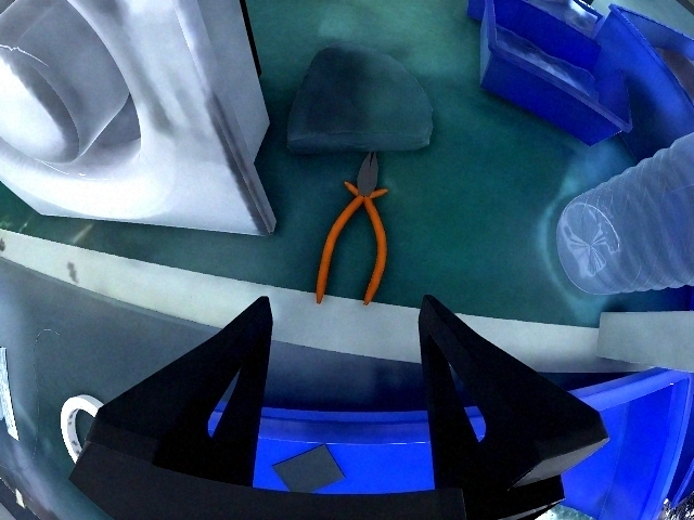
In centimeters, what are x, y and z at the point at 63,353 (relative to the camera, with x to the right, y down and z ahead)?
(-28.4, 9.4, 21.2)

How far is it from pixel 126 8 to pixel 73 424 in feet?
1.151

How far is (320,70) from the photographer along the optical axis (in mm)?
206

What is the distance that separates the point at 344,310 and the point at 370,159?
10.6 centimetres

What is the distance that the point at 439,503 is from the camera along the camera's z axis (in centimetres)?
3.5

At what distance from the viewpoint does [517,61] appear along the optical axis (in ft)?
0.552

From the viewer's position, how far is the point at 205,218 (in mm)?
196

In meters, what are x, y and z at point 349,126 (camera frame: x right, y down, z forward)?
(0.002, -0.089, 0.195)

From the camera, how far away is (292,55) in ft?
0.785

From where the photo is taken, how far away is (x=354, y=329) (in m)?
0.202

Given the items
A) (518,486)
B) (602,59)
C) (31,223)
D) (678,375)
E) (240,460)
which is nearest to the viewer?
(518,486)

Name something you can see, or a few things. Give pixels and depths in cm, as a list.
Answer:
- small blue parts bin (561, 38): 19.0 cm
- white tape roll (67, 411): 19.1 cm
- orange pliers (367, 172): 21.0 cm

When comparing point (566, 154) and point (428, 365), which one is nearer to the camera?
point (428, 365)

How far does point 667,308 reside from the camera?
7.44 inches

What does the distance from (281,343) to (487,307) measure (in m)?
0.145

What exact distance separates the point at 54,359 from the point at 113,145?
22.6 centimetres

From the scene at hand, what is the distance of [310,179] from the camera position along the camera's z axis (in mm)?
221

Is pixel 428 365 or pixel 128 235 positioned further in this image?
pixel 128 235
